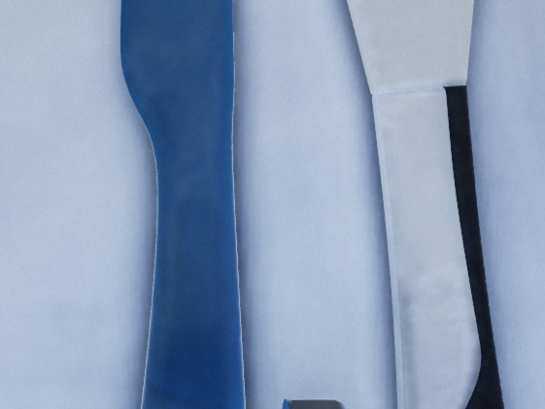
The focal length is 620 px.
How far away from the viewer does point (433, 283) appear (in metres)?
0.111

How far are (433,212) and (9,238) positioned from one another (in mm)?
77

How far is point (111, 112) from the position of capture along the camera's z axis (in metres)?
0.113

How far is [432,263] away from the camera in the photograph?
11.1 cm

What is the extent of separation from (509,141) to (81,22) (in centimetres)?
8.4

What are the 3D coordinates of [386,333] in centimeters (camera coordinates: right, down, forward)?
(2.1, 2.4, 11.9)

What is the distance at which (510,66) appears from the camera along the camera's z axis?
0.400ft

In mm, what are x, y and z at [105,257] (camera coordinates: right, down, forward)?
(-31, 10, 113)

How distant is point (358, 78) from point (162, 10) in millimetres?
39

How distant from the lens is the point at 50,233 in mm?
111

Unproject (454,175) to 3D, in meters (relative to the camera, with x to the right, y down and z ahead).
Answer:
(0.031, -0.005, 0.111)

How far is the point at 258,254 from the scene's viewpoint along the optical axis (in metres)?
0.116

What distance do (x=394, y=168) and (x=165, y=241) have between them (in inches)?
1.65

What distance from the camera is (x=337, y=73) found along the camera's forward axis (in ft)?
0.388

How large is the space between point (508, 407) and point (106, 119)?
92 mm

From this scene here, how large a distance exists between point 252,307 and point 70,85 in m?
0.054

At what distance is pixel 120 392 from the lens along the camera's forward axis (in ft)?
0.370

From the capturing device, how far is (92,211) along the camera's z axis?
0.112 meters
